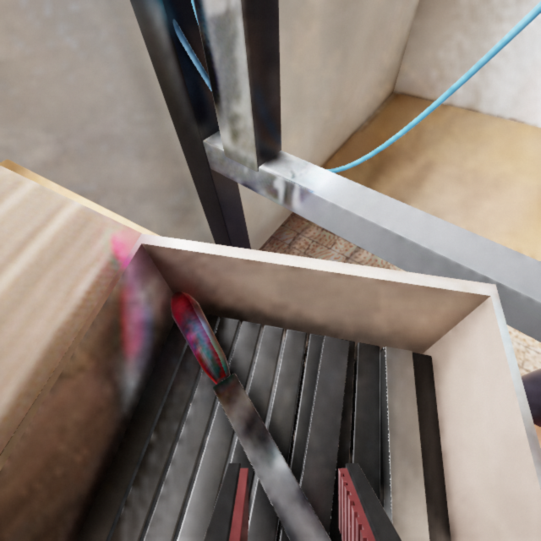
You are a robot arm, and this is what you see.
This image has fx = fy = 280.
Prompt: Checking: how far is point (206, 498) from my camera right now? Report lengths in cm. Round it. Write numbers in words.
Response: twelve centimetres

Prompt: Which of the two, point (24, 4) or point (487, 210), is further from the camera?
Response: point (487, 210)

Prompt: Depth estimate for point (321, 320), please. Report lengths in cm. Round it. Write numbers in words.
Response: sixteen centimetres

